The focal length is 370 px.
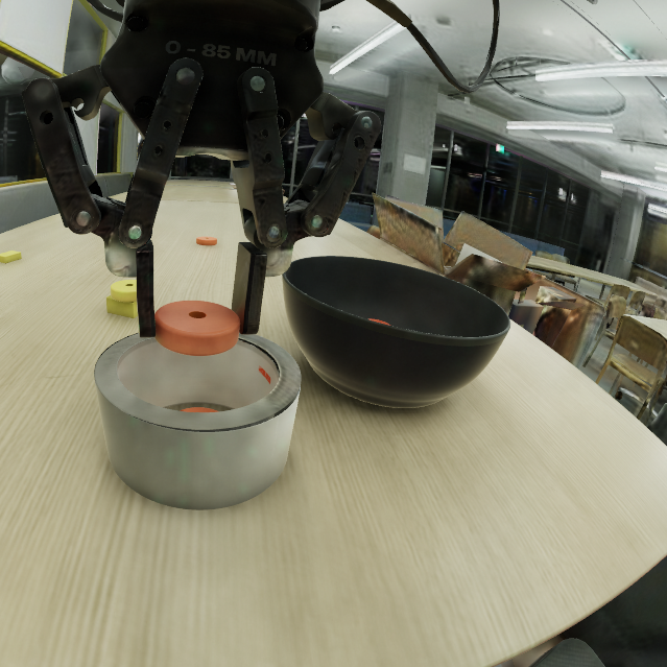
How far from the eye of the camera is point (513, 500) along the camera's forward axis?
18.0 cm

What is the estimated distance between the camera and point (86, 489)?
131mm

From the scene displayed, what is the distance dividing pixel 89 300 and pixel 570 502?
43.6cm

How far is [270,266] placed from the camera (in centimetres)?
14.8

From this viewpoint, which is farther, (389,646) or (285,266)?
(285,266)

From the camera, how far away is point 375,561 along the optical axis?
137 mm

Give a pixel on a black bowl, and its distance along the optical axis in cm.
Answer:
(323, 300), 33.1 cm

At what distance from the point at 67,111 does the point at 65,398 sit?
0.544 ft

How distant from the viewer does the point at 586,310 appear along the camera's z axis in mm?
861

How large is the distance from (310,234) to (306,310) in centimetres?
7.8

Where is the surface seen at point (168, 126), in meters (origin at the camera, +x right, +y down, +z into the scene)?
(-0.050, -0.067, 0.098)

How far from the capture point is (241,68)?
10.5 cm

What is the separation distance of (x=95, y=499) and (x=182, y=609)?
0.07 meters

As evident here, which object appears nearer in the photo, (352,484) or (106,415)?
(106,415)

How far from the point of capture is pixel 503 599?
0.12 metres

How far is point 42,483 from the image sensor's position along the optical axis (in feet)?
0.40

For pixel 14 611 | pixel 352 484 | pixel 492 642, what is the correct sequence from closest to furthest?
pixel 14 611
pixel 492 642
pixel 352 484

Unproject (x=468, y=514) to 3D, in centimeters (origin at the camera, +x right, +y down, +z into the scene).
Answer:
(7.2, 9.0, 16.8)
